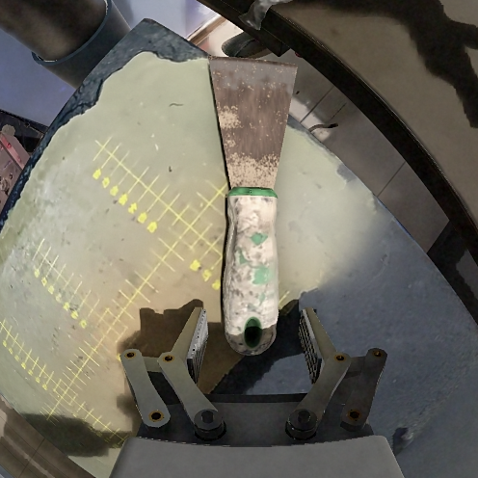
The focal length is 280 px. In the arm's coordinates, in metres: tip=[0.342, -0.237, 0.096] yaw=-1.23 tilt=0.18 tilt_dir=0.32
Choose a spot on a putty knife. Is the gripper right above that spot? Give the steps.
Putty knife: at (257, 111)
Spot straight below the gripper: (253, 315)
Error right in the image ≈ 0.002 m
Error up in the image ≈ 0.147 m
Image right, in the arm's axes = (cos(yaw), sin(yaw)) = (cos(-1.23), sin(-1.23)) = (0.334, -0.942)
Image up, in the arm's axes = (-sin(yaw), cos(yaw)) = (0.942, 0.334)
Move = error right × image right + error up × image up = 0.002 × (0.334, -0.942) + 0.147 × (0.942, 0.334) = (0.139, 0.047) m
Goal = tip + move = (0.342, -0.237) + (0.139, 0.047) = (0.481, -0.190) m
Distance to move = √(0.139² + 0.047²) = 0.147 m
Lined up (within 0.02 m)? 0.147 ≥ 0.02, so no
